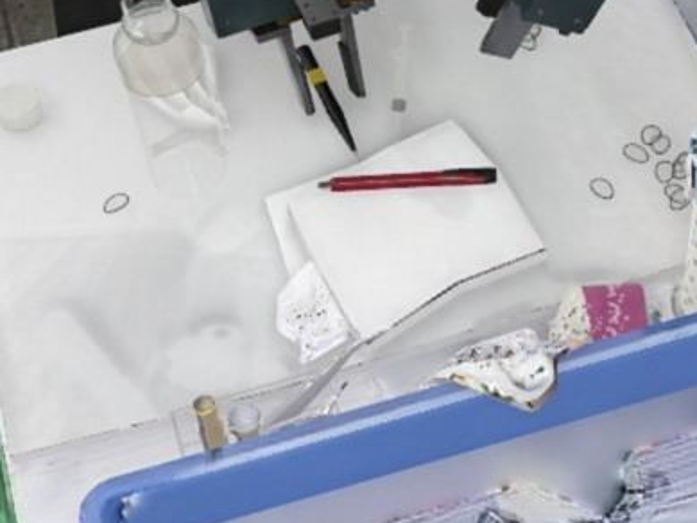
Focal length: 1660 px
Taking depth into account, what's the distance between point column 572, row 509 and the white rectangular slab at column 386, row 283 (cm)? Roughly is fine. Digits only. 21
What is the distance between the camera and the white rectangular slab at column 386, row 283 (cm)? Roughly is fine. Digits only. 116
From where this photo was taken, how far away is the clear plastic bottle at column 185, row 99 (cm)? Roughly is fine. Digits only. 118
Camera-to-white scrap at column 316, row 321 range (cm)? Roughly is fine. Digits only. 115
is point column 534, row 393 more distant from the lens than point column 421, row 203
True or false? False
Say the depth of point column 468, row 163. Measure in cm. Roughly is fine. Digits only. 122
